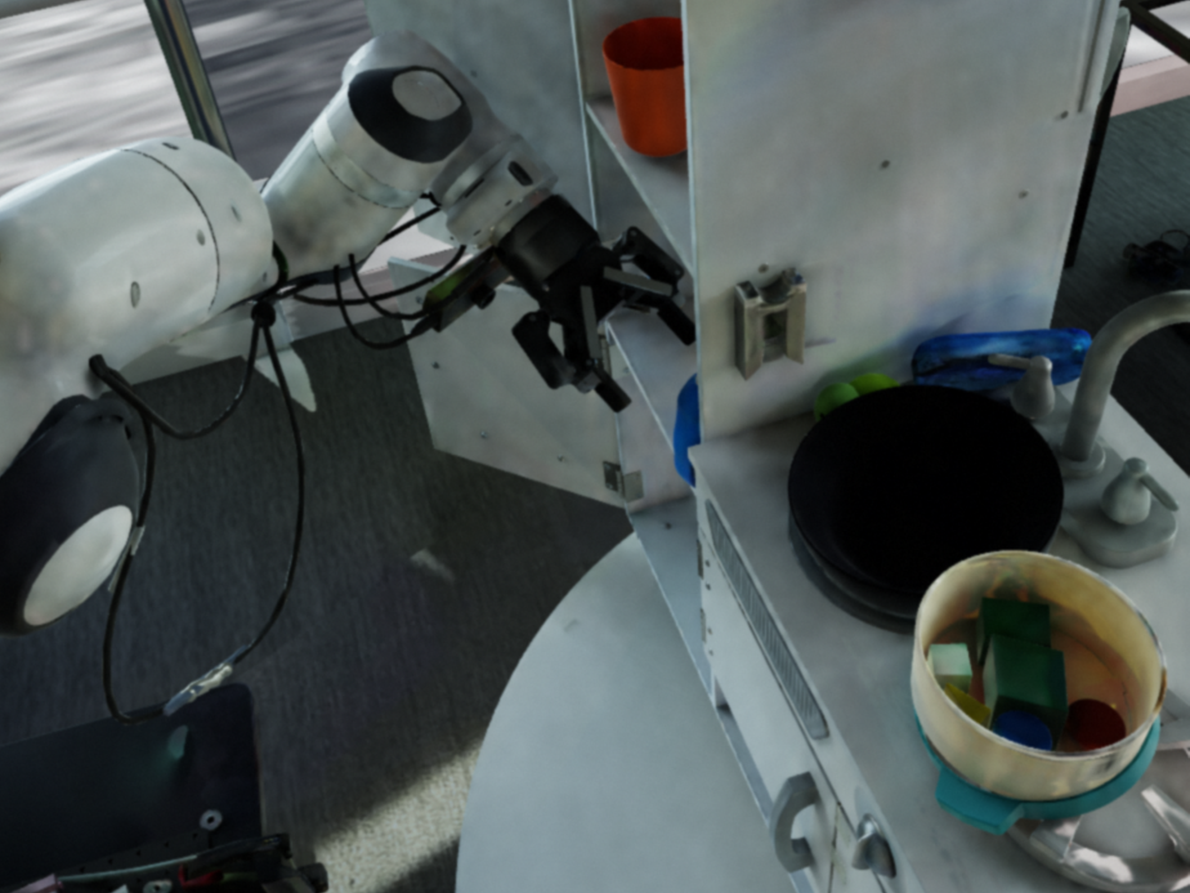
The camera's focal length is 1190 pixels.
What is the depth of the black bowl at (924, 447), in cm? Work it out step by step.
Physical size ~ 17.1 cm
Opposite edges: (806, 545), (1039, 432)
Size in pixels = sqrt((1039 - 806)**2 + (545 - 432)**2) = 259 px
Distance from the camera = focal length * physical size / size in pixels = 1190 * 17.1 / 259 = 78.6 cm
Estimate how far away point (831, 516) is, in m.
0.813
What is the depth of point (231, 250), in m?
0.651
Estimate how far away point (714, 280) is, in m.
0.783
